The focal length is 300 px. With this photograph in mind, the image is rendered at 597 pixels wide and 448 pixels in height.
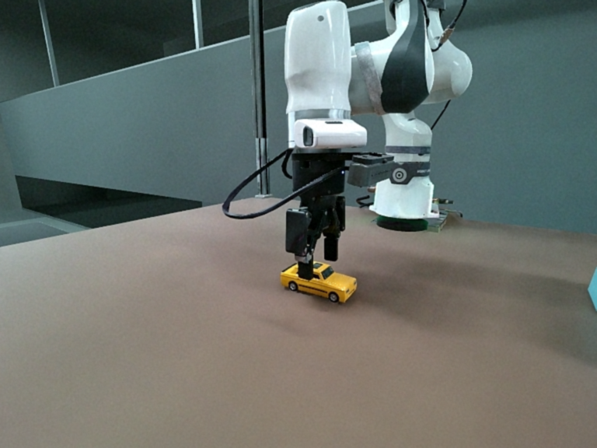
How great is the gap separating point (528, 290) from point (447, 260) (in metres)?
0.141

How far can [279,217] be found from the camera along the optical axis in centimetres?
94.8

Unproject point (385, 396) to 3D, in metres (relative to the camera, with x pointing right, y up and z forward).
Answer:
(0.077, -0.152, 0.268)

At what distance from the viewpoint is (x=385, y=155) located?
418 millimetres

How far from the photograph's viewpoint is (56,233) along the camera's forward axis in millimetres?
995

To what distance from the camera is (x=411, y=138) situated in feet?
2.402

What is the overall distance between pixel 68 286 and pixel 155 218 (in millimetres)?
473

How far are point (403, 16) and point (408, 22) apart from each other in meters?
0.014

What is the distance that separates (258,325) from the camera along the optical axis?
1.228ft

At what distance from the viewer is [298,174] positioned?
1.339 feet

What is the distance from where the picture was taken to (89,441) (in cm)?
22.8

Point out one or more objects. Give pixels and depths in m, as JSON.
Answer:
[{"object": "yellow toy car", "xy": [329, 281], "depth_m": 0.432}]

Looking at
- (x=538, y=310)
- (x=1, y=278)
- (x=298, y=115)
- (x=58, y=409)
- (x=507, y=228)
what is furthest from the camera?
(x=507, y=228)

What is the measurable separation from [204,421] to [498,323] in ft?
1.161

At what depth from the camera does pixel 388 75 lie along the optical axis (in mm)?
393

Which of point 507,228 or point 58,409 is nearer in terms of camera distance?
point 58,409

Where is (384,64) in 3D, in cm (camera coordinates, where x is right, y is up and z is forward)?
(11.2, 20.8, 39.4)

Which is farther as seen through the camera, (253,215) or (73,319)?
(73,319)
